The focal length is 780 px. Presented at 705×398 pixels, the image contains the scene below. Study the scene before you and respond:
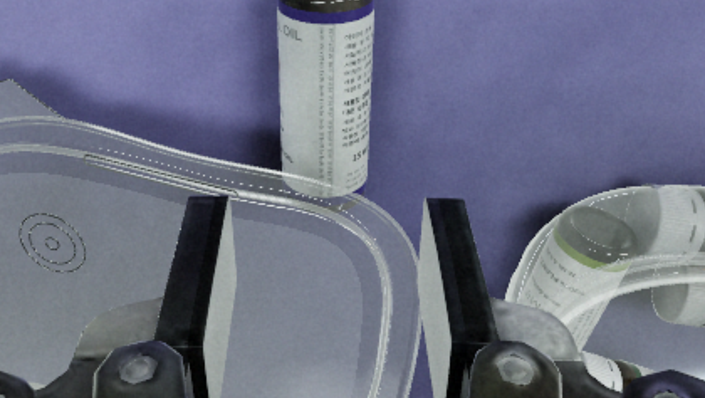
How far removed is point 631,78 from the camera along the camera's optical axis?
0.219m

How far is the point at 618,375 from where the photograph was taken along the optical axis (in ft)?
0.864

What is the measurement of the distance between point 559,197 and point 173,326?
0.159 metres

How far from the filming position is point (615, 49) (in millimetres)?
213

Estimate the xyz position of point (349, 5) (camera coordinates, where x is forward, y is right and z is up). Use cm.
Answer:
(17.9, -0.1, 4.5)

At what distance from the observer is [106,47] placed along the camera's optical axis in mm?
209

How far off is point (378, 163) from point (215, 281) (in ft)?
0.380

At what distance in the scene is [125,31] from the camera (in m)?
0.206

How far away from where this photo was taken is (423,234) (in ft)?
0.471

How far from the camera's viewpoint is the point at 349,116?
19.6 centimetres

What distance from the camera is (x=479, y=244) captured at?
252mm

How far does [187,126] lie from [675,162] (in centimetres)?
14.5

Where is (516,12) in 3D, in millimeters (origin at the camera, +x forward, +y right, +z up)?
(206, 43, 49)
